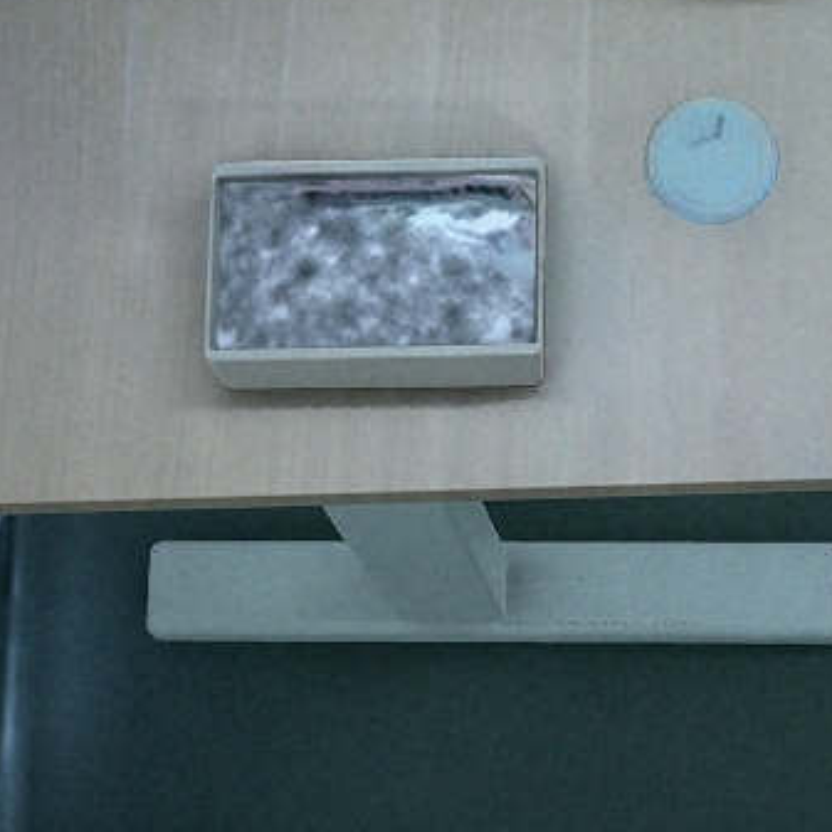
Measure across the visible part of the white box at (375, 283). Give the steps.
Physical span ≈ 12.7 cm
Opposite edges: (375, 158), (375, 390)
Apparent span = 390 - 158 = 232 px
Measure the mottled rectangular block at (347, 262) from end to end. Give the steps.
Physical span ≈ 17.4 cm
Opposite edges: (219, 265), (535, 259)
Apparent span = √((535 - 219)² + (265 - 259)²) = 316 px
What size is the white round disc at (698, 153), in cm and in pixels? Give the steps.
Physical span ≈ 7.5 cm
Opposite edges: (652, 130), (770, 189)
Apparent span = √((770 - 652)² + (189 - 130)²) = 132 px
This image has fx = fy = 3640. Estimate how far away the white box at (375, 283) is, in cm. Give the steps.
Depth = focal length · physical span / apparent span = 3640 · 12.7 / 232 = 199.3 cm
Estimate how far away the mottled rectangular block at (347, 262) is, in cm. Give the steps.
Depth = focal length · physical span / apparent span = 3640 · 17.4 / 316 = 200.4 cm
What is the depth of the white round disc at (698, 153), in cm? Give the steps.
Depth = focal length · physical span / apparent span = 3640 · 7.5 / 132 = 206.8 cm
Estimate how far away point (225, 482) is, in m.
2.01
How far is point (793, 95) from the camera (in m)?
2.03
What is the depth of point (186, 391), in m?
2.02
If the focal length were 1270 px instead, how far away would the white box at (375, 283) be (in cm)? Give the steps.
Depth = focal length · physical span / apparent span = 1270 · 12.7 / 232 = 69.5 cm
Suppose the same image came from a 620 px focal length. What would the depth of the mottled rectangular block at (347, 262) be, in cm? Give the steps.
Depth = focal length · physical span / apparent span = 620 · 17.4 / 316 = 34.1 cm
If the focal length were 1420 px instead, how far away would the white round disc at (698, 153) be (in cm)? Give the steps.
Depth = focal length · physical span / apparent span = 1420 · 7.5 / 132 = 80.7 cm
